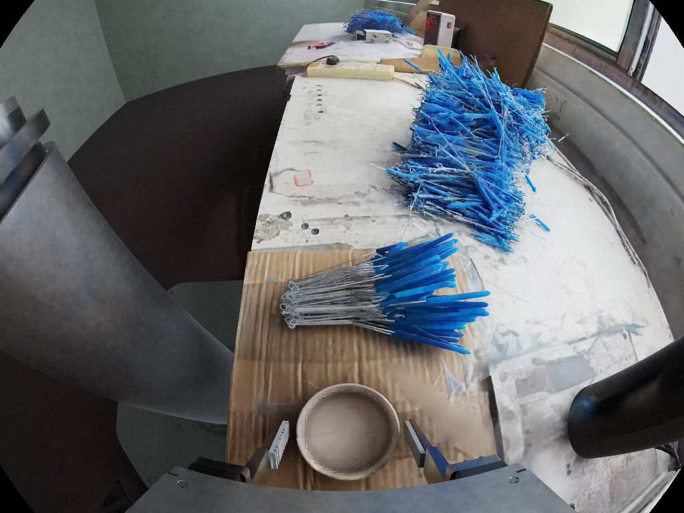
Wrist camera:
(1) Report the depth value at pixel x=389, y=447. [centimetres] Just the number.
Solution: 15.7
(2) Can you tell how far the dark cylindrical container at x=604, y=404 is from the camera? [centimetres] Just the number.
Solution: 12.1
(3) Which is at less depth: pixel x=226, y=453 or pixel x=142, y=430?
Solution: pixel x=226, y=453
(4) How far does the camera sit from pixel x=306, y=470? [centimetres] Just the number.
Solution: 15.9
